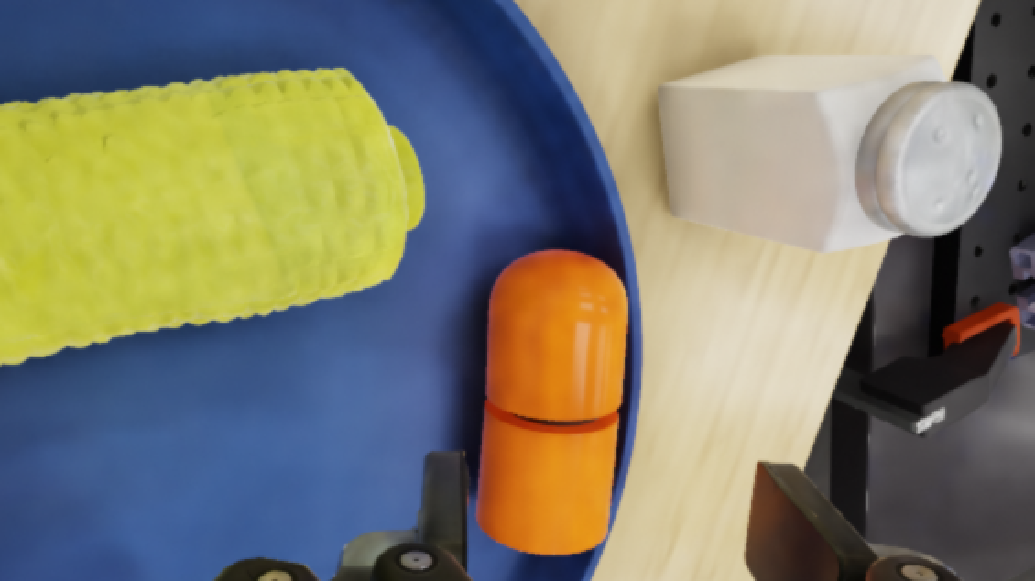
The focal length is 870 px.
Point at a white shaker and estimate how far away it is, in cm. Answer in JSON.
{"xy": [931, 160], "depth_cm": 16.7}
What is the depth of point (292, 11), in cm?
17.6
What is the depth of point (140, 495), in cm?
19.1
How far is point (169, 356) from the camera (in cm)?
18.6
